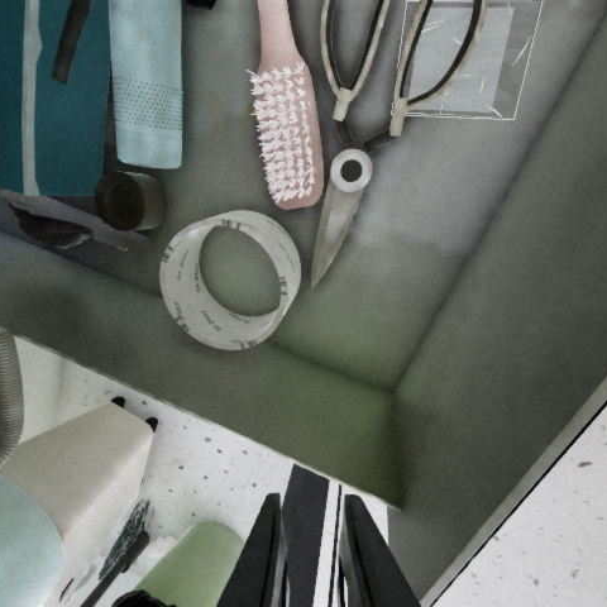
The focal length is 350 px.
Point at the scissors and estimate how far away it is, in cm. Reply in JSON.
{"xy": [350, 183], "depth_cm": 19.6}
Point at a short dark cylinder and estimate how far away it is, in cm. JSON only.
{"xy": [137, 191], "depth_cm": 21.2}
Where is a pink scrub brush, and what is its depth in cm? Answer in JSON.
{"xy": [283, 90], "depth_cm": 19.3}
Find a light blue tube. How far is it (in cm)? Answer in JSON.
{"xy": [141, 37], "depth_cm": 17.3}
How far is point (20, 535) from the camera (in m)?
0.49
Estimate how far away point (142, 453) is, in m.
0.82
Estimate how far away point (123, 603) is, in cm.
73.7
